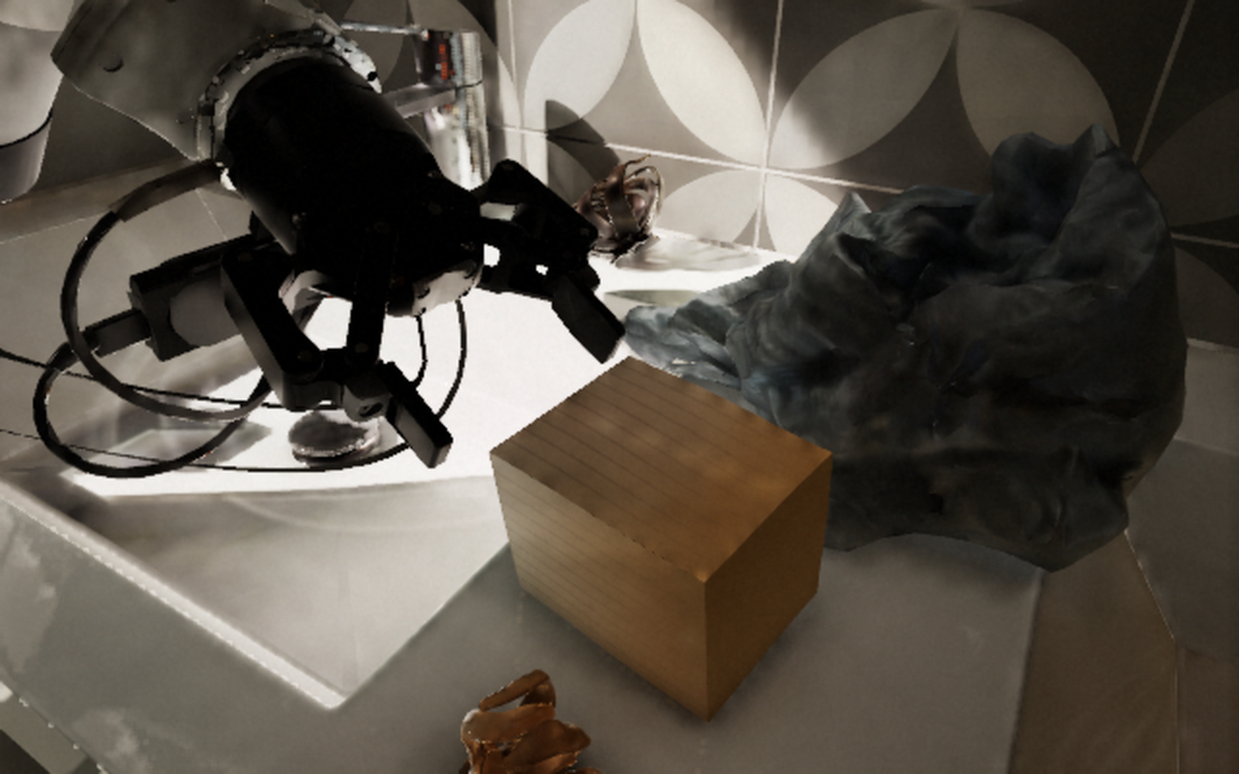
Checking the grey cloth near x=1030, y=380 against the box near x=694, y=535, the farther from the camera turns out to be the grey cloth.
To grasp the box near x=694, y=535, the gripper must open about 0.11 m.
